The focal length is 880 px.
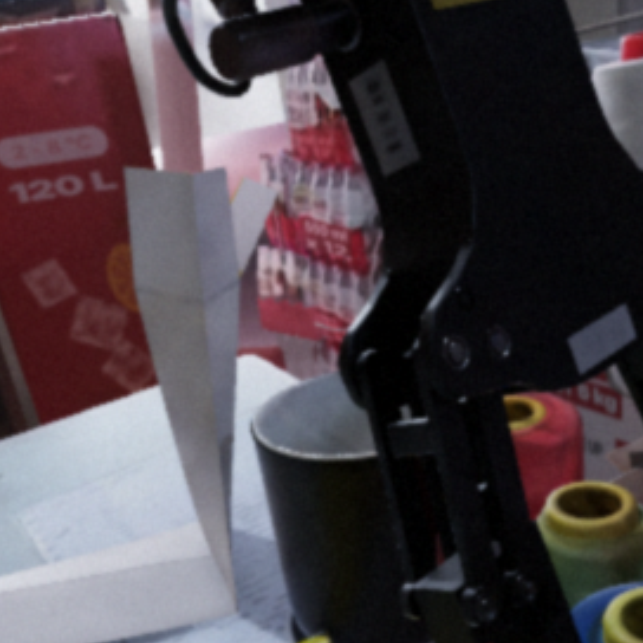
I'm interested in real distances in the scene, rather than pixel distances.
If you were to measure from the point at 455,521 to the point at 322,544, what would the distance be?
0.184m

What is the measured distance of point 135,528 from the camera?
46.6cm

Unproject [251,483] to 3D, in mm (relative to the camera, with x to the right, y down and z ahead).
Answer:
(-39, 92, 493)

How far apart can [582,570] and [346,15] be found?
0.476 feet

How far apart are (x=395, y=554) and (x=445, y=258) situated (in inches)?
7.30

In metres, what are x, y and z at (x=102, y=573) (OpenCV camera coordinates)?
(-0.101, 0.117, 0.403)

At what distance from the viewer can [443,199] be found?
15.9 cm

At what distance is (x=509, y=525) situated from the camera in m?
0.148

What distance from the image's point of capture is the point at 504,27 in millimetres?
165

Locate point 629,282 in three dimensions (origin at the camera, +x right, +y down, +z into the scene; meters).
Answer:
(0.061, -0.007, 0.175)

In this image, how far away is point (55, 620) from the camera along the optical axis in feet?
1.235

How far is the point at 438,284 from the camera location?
0.160 metres

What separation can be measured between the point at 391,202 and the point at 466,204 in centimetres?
2.0

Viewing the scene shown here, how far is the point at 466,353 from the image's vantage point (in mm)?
145

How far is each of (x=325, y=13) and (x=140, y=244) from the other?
21.8 cm

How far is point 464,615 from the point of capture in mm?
141

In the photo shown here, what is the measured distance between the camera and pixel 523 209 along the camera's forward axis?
160mm

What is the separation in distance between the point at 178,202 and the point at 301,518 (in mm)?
125
